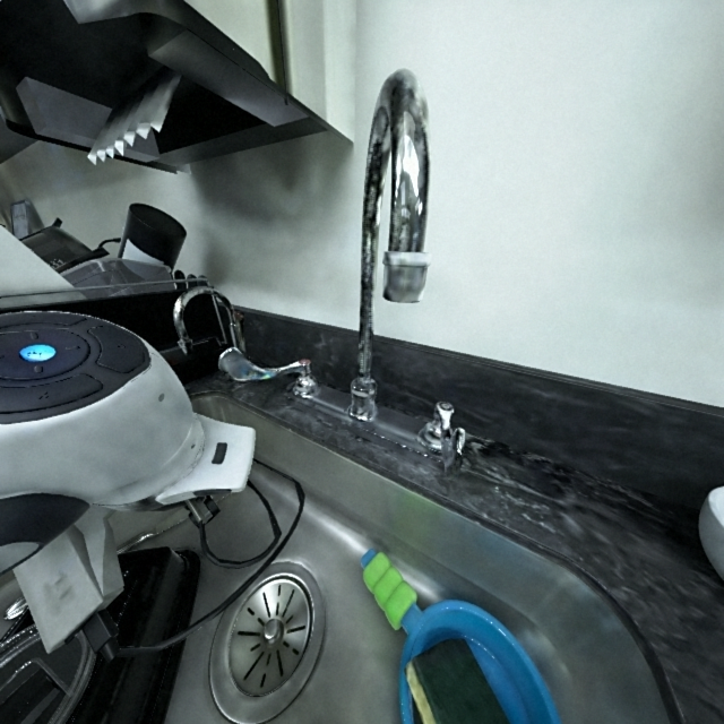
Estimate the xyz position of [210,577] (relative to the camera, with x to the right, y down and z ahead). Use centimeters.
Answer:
(-18.6, 26.5, 28.1)

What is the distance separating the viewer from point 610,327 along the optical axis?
219 mm

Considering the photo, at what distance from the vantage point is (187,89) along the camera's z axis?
0.805 feet

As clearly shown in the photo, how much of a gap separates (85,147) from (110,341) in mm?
399

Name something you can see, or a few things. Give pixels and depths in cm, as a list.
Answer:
- sink strainer basket (283, 605): 27.3 cm
- grey serrated strip (149, 113): 19.7 cm
- faucet spout (404, 276): 10.4 cm

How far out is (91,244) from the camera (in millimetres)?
730

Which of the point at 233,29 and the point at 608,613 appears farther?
the point at 608,613

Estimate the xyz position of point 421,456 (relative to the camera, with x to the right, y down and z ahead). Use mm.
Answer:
(67, 107, 259)

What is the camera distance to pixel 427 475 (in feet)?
0.815

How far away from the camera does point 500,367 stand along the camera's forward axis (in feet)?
0.860

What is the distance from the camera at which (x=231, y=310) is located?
1.183ft

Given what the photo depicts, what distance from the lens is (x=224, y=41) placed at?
140mm

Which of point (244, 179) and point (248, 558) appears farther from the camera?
point (244, 179)

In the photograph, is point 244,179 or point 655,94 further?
point 244,179

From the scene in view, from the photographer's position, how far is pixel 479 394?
0.937ft

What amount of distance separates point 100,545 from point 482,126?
0.492 metres

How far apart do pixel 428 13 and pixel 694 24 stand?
0.613 feet

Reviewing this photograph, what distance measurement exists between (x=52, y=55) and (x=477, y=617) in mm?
657
